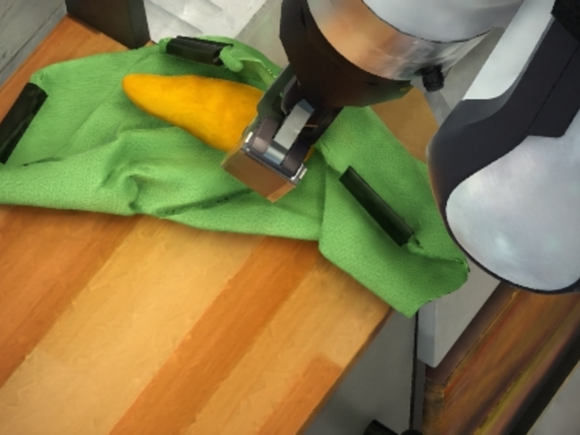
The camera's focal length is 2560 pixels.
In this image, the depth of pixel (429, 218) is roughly 1.31 meters.
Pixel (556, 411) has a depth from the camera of 1.91 meters.
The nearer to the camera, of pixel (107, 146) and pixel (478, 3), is pixel (478, 3).
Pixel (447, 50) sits 1.12 meters from the camera.
